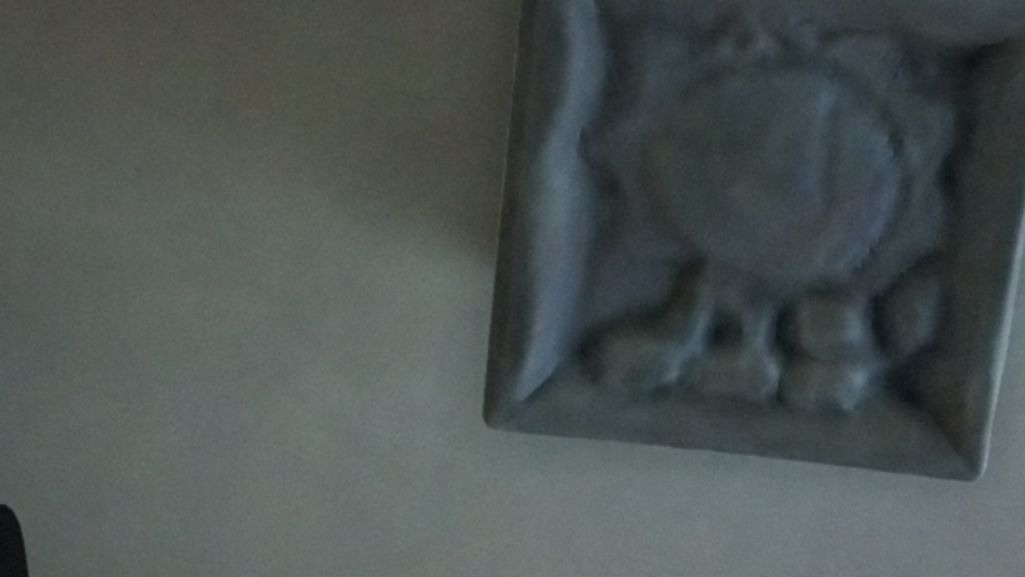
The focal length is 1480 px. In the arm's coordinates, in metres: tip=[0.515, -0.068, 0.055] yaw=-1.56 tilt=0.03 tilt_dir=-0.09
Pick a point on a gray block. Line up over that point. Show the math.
Gray block: at (749, 201)
Going straight down, the gripper lands at: (706, 306)
Gap right in the image ≈ 0.004 m
Gap up in the image ≈ 0.012 m
Image right, in the arm's axes = (cos(yaw), sin(yaw)) = (cos(-1.56), sin(-1.56)) = (0.011, -1.000)
Image up, in the arm's axes = (-sin(yaw), cos(yaw)) = (1.000, 0.011)
Move = gap right × image right + gap up × image up = 0.004 × (0.011, -1.000) + 0.012 × (1.000, 0.011) = (0.012, -0.004) m
New position = tip + move = (0.515, -0.068) + (0.012, -0.004) = (0.527, -0.072) m
Distance to move = √(0.012² + (-0.004)²) = 0.013 m
Lined up before moving (within 0.02 m)? 0.013 < 0.02, so yes
